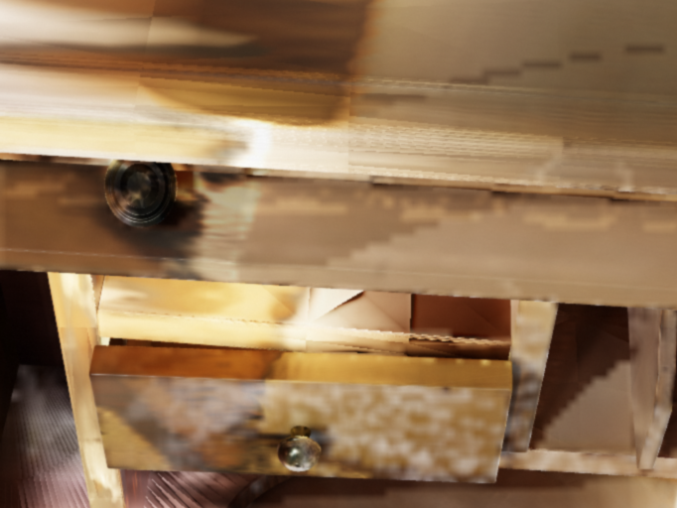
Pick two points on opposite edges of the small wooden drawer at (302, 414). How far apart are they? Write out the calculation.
True span ≈ 19.8 cm
Endpoints: (94, 402), (506, 426)
Span in the image = sqrt((506 - 94)^2 + (426 - 402)^2) = 413 px
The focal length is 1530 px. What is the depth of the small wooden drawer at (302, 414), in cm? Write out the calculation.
Depth = focal length * true span / span in the image = 1530 * 19.8 / 413 = 73.4 cm
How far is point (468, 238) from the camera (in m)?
0.599
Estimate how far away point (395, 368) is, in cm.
71.8
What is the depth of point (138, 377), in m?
0.714
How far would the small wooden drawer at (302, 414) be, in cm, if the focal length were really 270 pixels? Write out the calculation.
Depth = focal length * true span / span in the image = 270 * 19.8 / 413 = 12.9 cm
